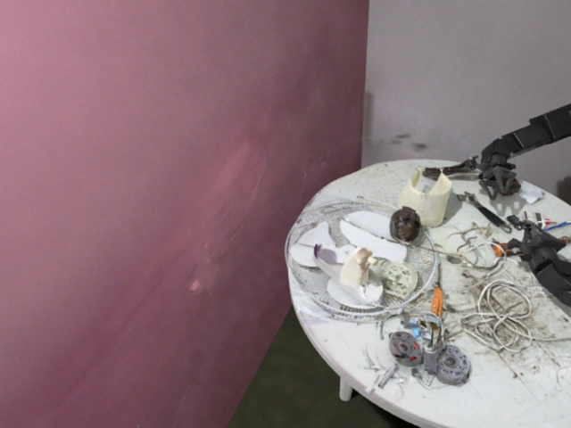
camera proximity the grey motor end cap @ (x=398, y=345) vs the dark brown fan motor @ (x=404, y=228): The grey motor end cap.
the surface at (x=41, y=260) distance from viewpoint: 64.2 centimeters.
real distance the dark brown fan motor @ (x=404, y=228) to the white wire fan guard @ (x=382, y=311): 30.3 centimeters.
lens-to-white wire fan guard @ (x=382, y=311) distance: 100.2 centimeters.
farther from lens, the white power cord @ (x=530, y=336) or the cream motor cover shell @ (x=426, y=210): The cream motor cover shell.
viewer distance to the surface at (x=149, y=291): 91.9 centimeters.
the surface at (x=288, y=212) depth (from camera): 163.2 centimeters.
